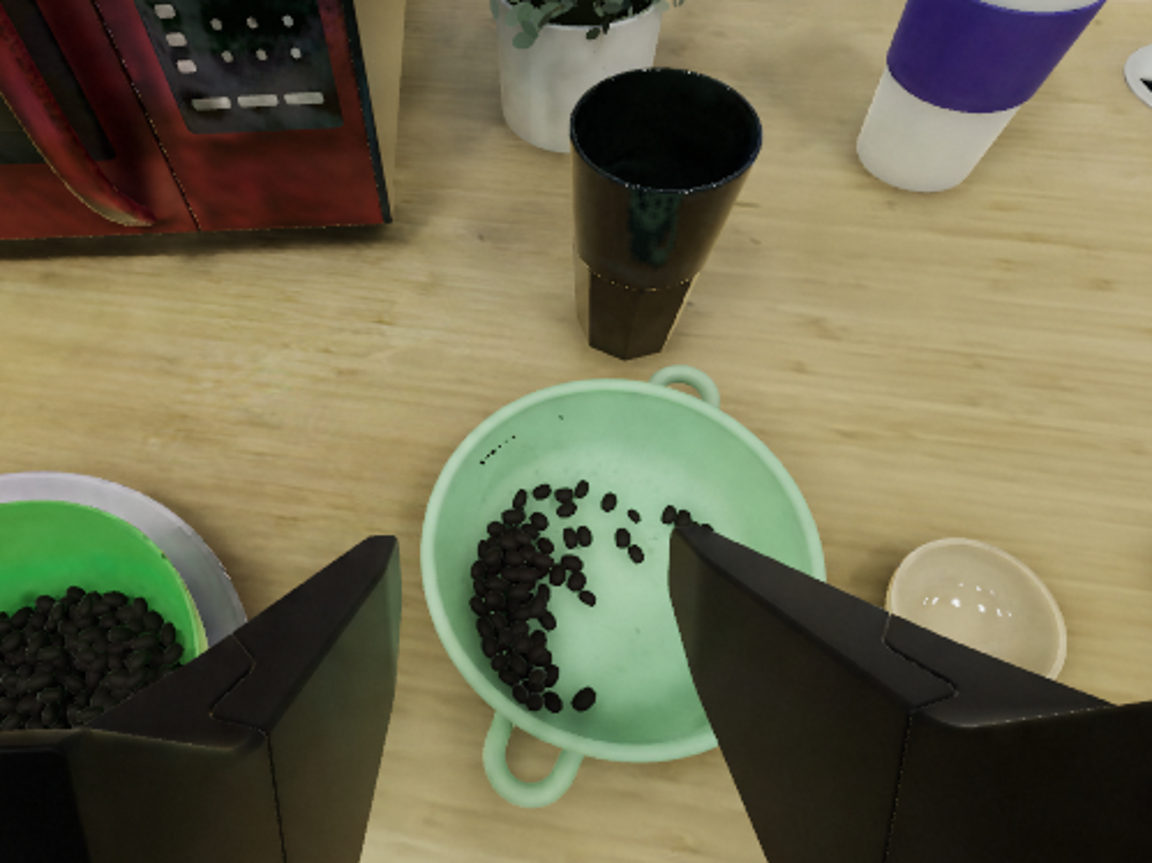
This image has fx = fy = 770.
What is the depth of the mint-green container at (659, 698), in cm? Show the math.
True size ≈ 15.5 cm
Edge pixels: (559, 383), (687, 756)
Apparent size = √((687 − 559)² + (756 − 383)²) = 394 px
Distance = focal length × true size / apparent size = 770 × 15.5 / 394 = 30.3 cm
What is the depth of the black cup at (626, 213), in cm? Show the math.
True size ≈ 13.0 cm
Edge pixels: (577, 318), (694, 71)
Apparent size = √((694 − 577)² + (318 − 71)²) = 273 px
Distance = focal length × true size / apparent size = 770 × 13.0 / 273 = 36.7 cm
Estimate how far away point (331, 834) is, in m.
0.073
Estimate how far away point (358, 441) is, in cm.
39.4
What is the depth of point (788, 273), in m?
0.439
